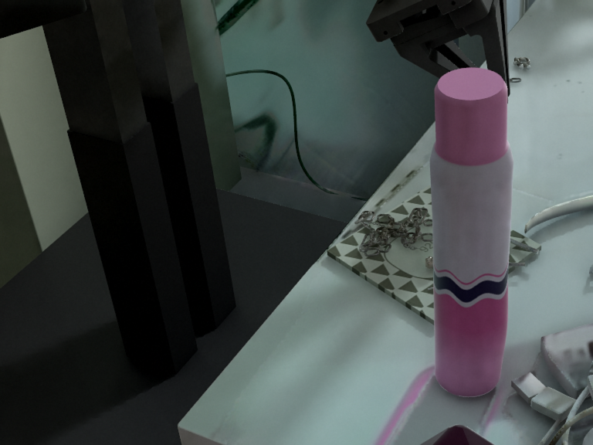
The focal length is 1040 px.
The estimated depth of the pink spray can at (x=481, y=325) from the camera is 511 mm.
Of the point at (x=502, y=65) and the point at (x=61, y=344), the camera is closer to the point at (x=502, y=65).
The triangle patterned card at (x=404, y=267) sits 624 mm from the camera.
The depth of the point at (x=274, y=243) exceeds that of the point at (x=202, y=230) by 227 mm.
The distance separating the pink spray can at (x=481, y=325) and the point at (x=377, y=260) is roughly 131 mm.
